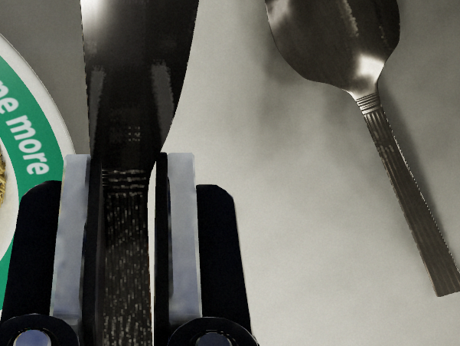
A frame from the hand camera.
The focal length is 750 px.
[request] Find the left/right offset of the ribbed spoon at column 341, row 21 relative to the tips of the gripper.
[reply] 6.7 centimetres to the right
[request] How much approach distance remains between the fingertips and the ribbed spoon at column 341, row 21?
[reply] 11.2 centimetres
